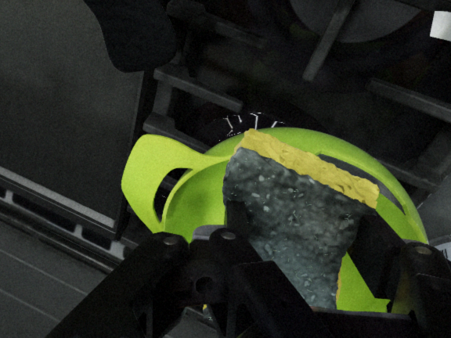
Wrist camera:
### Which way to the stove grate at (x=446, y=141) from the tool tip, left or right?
right

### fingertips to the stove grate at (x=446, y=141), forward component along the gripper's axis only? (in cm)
14.6

